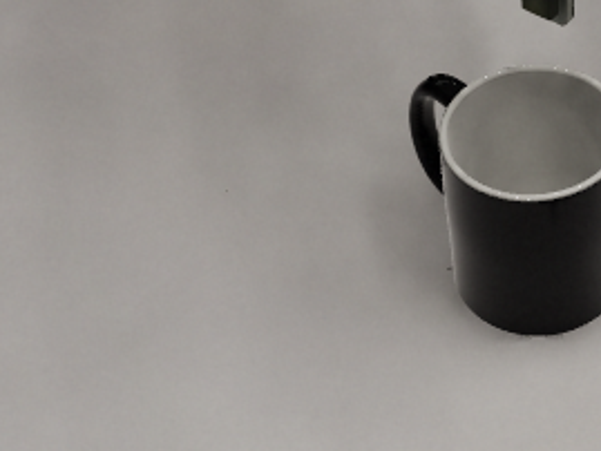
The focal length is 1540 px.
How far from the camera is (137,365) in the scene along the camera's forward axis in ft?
2.398

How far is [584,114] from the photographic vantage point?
2.267 ft

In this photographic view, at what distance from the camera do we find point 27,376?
736mm

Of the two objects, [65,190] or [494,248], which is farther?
[65,190]

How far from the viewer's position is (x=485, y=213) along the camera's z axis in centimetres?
65.0

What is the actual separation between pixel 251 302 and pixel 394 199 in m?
0.092

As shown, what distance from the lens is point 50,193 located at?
0.812 metres

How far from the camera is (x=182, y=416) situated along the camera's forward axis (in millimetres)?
708

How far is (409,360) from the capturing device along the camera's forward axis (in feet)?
2.327

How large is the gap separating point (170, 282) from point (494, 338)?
0.163 meters

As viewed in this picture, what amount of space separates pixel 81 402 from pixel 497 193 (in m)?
0.222

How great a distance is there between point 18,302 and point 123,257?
0.055 metres

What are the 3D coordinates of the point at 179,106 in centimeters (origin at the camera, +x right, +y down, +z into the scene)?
(-6.5, -6.5, 84.1)

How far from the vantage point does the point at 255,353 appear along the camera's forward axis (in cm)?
72.5

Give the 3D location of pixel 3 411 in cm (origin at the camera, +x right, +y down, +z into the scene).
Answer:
(-13.6, 8.6, 72.5)

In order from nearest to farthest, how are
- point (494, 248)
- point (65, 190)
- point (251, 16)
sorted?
point (494, 248)
point (65, 190)
point (251, 16)

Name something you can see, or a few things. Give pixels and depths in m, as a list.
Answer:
- mug (550, 275): 0.671 m
